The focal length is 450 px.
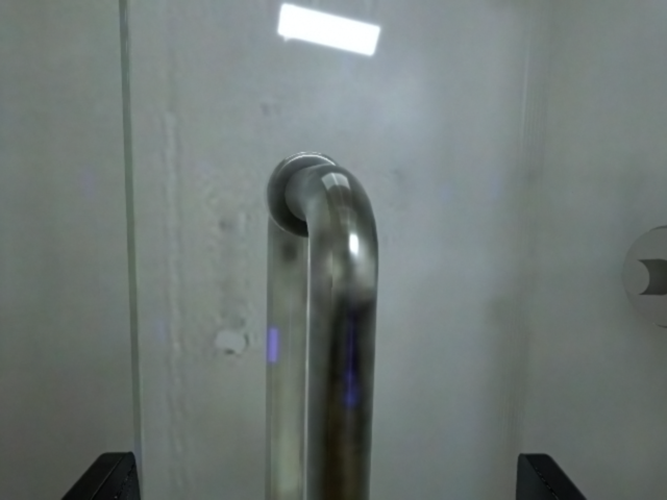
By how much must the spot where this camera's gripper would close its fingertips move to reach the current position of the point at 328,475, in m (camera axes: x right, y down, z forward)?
(0.000, 0.013, 0.017)

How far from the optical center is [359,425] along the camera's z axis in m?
0.13

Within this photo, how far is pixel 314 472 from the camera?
136 mm

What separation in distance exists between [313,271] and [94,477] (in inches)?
2.79

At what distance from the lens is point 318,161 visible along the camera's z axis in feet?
0.56

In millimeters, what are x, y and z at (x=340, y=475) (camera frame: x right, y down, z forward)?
(2, 67, 132)

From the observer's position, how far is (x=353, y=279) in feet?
0.41

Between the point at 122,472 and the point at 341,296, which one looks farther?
the point at 341,296

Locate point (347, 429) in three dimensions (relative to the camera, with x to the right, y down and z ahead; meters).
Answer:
(0.004, 0.053, 0.131)

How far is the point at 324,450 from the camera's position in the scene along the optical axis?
0.435 feet

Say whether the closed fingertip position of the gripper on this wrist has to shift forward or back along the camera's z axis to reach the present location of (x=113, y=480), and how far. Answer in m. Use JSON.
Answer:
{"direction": "back", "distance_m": 0.025}

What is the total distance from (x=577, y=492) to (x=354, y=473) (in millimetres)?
66

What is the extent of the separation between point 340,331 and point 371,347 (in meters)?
0.01

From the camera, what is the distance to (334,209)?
0.420 feet

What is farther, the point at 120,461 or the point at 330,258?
the point at 330,258

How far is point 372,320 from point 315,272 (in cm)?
2.2

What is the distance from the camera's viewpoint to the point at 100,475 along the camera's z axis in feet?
0.30

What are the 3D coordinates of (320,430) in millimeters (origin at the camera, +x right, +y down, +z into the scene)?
(-4, 54, 133)

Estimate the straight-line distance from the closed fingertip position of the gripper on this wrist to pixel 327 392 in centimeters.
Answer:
1.9

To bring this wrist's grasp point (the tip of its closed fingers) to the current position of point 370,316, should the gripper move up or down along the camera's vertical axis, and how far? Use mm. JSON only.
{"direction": "up", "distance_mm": 35}

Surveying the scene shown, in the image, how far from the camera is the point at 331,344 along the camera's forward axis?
12.8cm

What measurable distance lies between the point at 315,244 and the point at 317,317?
2.1cm

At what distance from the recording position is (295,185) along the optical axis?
153mm

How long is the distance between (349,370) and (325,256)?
34mm

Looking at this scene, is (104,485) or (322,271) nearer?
(104,485)
